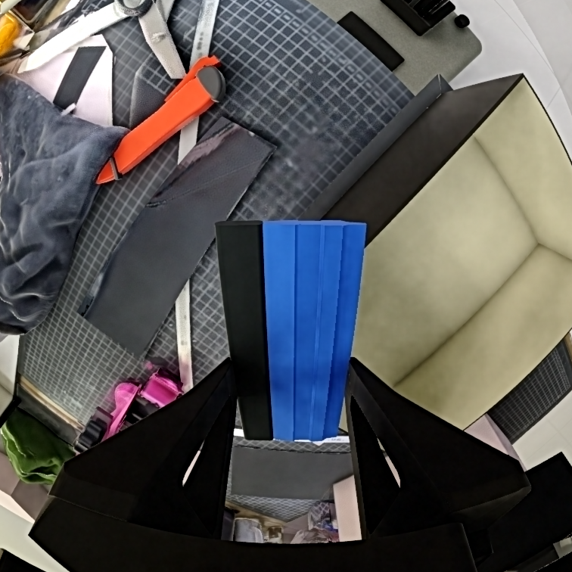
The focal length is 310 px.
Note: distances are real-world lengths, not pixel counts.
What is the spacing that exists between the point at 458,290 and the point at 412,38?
768mm

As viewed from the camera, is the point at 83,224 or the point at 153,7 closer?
the point at 153,7

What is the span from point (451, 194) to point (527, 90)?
12.7 centimetres

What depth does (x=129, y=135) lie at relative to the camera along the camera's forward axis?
202 millimetres

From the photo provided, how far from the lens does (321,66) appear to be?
19.9 centimetres

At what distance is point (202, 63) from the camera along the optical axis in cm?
18.3

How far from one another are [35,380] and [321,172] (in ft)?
1.564

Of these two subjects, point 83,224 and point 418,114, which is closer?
point 418,114

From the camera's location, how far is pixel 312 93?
8.20 inches

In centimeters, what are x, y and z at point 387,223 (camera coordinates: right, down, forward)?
(4.9, -3.0, 14.4)

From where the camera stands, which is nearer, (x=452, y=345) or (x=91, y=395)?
(x=452, y=345)

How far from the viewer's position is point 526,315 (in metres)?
0.225

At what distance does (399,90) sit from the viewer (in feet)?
0.671

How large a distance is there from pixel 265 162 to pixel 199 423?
0.206m

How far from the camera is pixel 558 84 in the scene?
2.395 feet

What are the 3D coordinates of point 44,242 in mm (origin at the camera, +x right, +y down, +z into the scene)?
(-223, -38, 222)

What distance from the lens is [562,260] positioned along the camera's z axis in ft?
0.704
